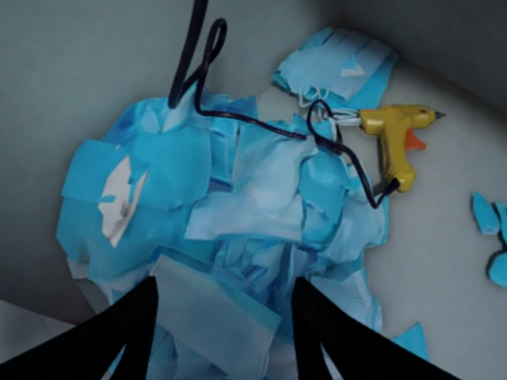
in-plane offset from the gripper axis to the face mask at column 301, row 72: right by 0.090 m; up by 0.072 m
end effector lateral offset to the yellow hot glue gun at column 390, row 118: right by 0.178 m
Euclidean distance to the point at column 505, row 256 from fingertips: 0.284 m
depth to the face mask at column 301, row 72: 0.339 m
